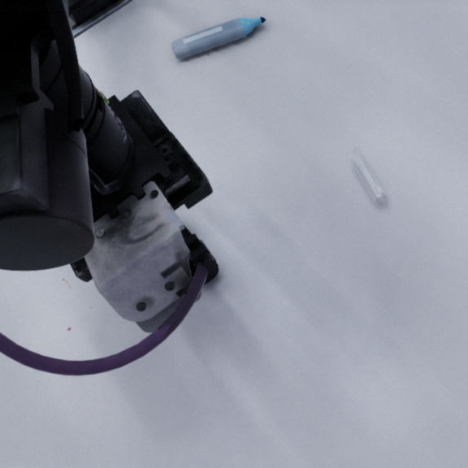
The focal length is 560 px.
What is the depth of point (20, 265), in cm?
26.2
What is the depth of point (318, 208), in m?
0.473
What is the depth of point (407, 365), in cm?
38.9
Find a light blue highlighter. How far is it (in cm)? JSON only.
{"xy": [197, 42], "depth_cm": 60.5}
